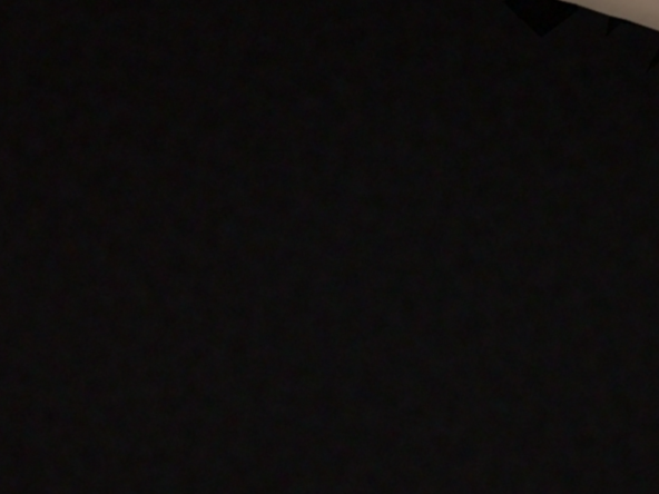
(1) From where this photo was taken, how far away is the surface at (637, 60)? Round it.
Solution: 35 inches from the camera.
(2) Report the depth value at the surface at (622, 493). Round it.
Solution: I'd estimate 32 inches.
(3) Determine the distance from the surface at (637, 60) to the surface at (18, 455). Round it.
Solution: The distance is about 7 inches.
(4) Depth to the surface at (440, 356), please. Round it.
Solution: About 33 inches from the camera.
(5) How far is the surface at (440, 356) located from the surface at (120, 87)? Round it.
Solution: I'd say 4 inches.
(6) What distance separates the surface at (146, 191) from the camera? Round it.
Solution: It's 34 inches away.
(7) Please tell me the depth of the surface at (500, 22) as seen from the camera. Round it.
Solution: The camera is 36 inches from the surface at (500, 22).
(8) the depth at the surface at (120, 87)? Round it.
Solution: Its depth is about 35 inches.
